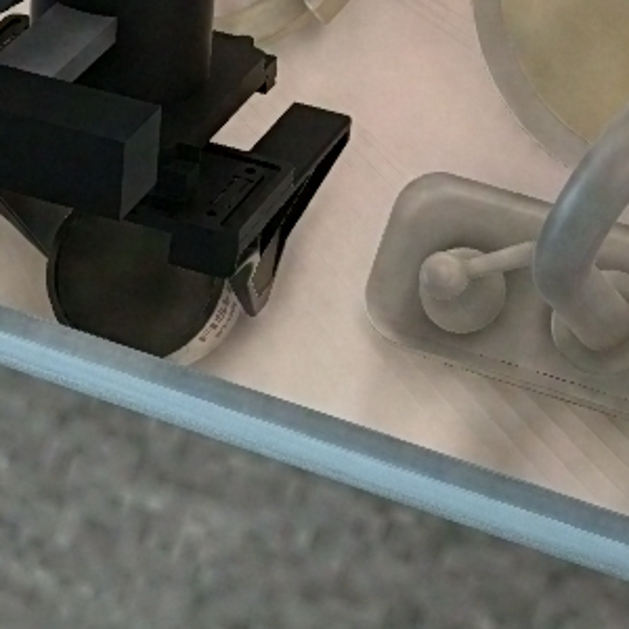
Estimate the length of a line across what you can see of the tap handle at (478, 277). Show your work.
Physical size ≈ 2.6 cm
Edge pixels: (476, 249), (483, 326)
Size in the image = sqrt((483 - 476)^2 + (326 - 249)^2) = 77 px
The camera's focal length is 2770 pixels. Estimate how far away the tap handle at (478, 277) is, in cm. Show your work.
Depth = focal length * physical size / size in the image = 2770 * 2.6 / 77 = 93.5 cm
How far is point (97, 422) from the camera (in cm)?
150.4
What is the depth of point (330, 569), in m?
1.45
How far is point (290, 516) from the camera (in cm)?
146.4
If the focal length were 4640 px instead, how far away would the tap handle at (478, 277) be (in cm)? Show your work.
Depth = focal length * physical size / size in the image = 4640 * 2.6 / 77 = 156.7 cm
